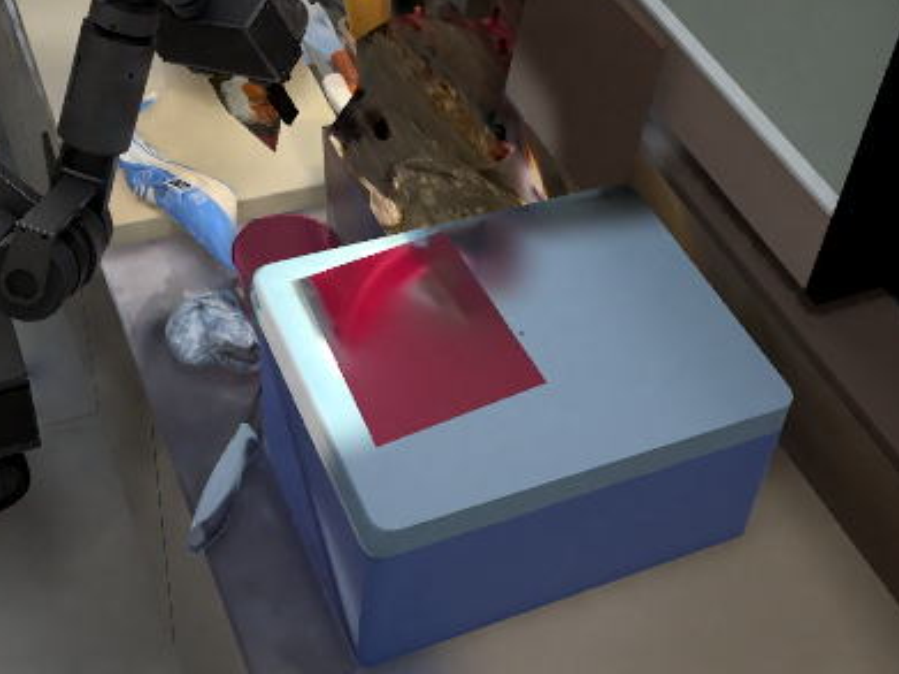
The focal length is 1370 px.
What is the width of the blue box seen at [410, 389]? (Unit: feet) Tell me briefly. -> 1.5 ft or so.
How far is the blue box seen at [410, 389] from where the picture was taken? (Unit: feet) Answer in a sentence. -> The depth is 4.0 ft.
